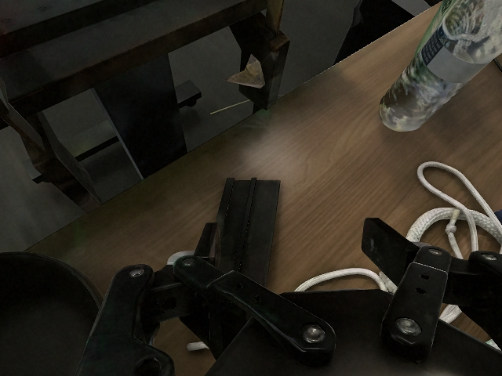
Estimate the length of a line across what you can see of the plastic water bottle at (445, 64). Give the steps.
Actual size ≈ 6.1 cm
Edges: (422, 47), (468, 81)
Size in pixels = √((468 - 422)² + (81 - 47)²) = 57 px
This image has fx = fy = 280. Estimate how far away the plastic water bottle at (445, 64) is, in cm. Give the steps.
Depth = focal length · actual size / size in pixels = 280 · 6.1 / 57 = 30.0 cm
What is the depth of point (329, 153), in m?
0.353
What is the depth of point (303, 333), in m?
0.072
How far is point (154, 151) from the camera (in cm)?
48.3
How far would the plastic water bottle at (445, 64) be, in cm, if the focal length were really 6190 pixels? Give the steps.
Depth = focal length · actual size / size in pixels = 6190 · 6.1 / 57 = 662.4 cm
